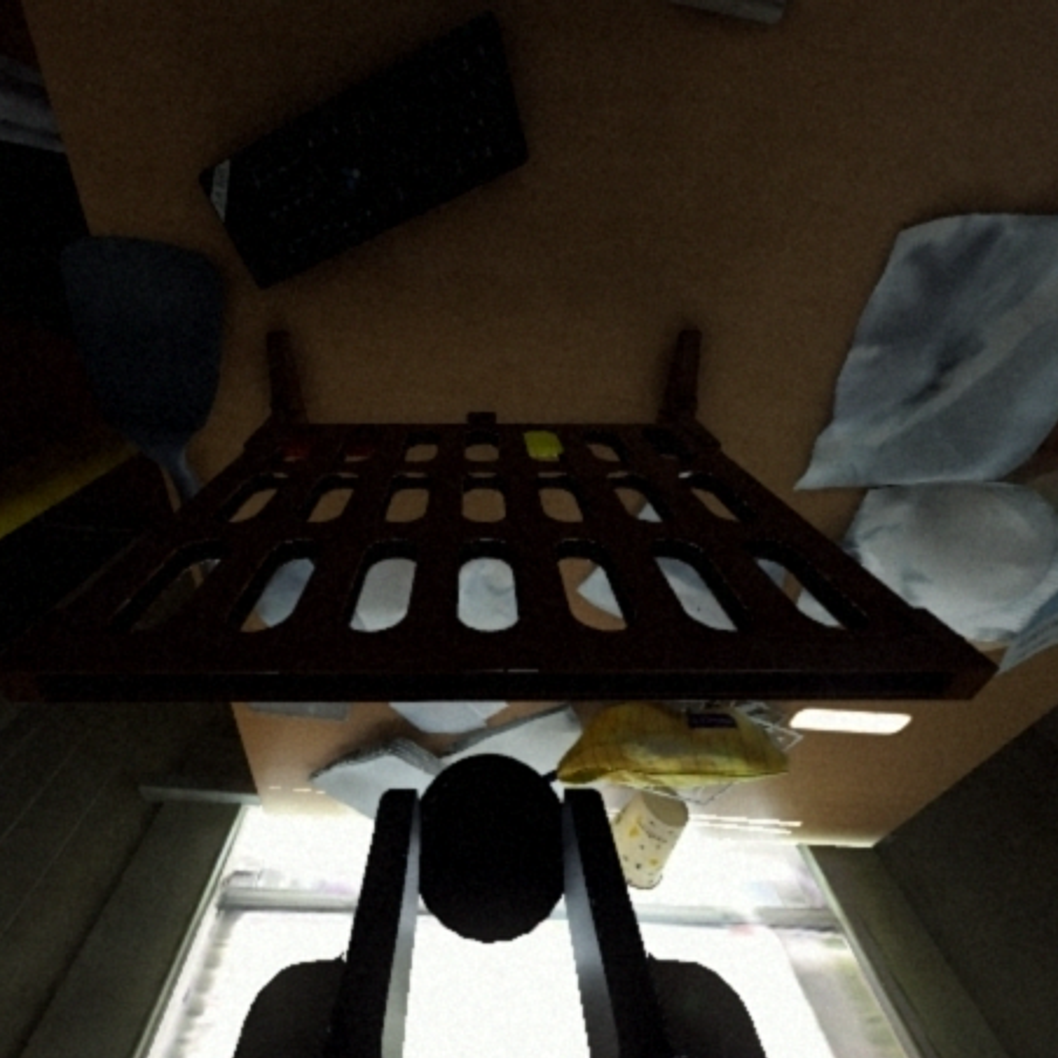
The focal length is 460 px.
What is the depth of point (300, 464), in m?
0.230
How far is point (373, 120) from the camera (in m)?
0.219
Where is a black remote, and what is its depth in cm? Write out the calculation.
Location: (275, 216)
Edges: (231, 239), (512, 83)
Size in the image = sqrt((512 - 231)^2 + (239 - 83)^2) = 321 px
True size ≈ 15.8 cm
Depth = focal length * true size / size in the image = 460 * 15.8 / 321 = 22.6 cm
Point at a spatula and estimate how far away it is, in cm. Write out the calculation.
Location: (155, 368)
Edges: (81, 371), (220, 371)
Size in the image = 220 - 81 = 139 px
True size ≈ 8.4 cm
Depth = focal length * true size / size in the image = 460 * 8.4 / 139 = 27.8 cm
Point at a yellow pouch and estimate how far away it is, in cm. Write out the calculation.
Location: (679, 761)
Edges: (666, 786), (668, 707)
Size in the image = sqrt((668 - 666)^2 + (786 - 707)^2) = 79 px
True size ≈ 7.7 cm
Depth = focal length * true size / size in the image = 460 * 7.7 / 79 = 44.8 cm
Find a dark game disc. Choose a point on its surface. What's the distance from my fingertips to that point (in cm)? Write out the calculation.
Where the fingertips would meet: pixel (489, 817), depth ≈ 9.4 cm
Dark game disc: pixel (469, 832), depth ≈ 9.4 cm
Ahead = object depth - fingertip depth = 9.4 - 9.4 = 0.0 cm
Right of the fingertips ≈ -0.4 cm
Down from the fingertips ≈ 0.3 cm
Total distance = sqrt(ahead^2 + right^2 + down^2) = sqrt(0.0^2 + (-0.4)^2 + 0.3^2) = 0.5 cm
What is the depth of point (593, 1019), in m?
0.068
